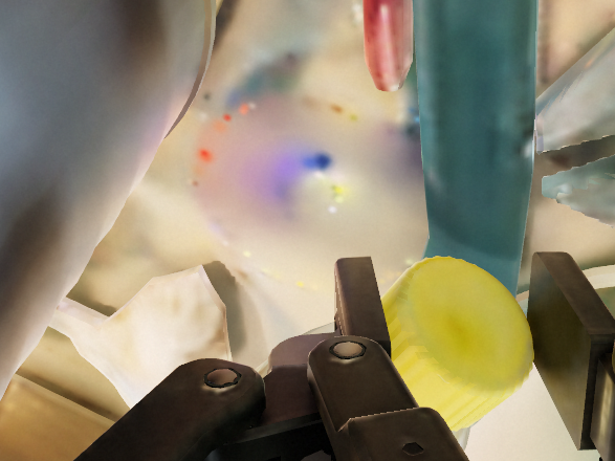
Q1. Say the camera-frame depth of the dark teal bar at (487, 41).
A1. ~161 mm

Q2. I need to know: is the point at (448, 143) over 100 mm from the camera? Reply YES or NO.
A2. YES

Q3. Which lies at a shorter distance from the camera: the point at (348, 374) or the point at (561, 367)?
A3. the point at (348, 374)

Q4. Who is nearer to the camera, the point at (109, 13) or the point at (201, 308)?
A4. the point at (109, 13)

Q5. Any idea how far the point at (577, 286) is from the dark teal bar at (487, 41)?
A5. ~50 mm

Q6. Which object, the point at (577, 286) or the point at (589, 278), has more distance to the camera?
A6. the point at (589, 278)

